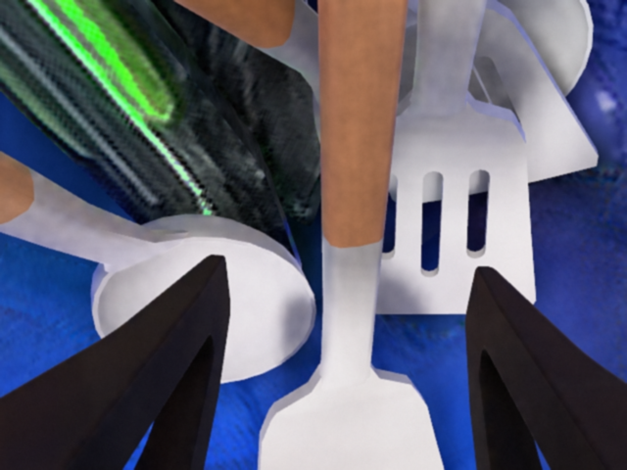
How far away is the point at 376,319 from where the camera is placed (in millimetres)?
249

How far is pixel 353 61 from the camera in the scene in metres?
0.11

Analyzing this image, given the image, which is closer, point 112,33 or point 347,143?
point 347,143

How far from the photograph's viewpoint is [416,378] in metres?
0.24

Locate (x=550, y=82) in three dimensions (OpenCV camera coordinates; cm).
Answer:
(6.9, -4.4, 18.3)

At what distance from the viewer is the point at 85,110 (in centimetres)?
16.7

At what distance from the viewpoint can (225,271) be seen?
11.5 cm

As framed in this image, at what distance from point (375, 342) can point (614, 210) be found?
9.8cm

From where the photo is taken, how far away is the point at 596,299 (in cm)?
21.8

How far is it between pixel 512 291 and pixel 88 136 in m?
0.12

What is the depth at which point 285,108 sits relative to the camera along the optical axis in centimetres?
20.0

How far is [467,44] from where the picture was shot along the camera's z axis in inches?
5.17

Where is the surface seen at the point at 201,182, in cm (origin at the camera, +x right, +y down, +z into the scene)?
(-3.4, -1.6, 19.0)

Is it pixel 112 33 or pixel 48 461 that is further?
pixel 112 33

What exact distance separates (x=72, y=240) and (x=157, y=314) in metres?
0.06

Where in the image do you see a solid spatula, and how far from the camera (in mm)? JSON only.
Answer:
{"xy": [343, 391], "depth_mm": 177}

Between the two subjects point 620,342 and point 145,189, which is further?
point 620,342

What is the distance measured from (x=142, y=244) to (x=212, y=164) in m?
0.04
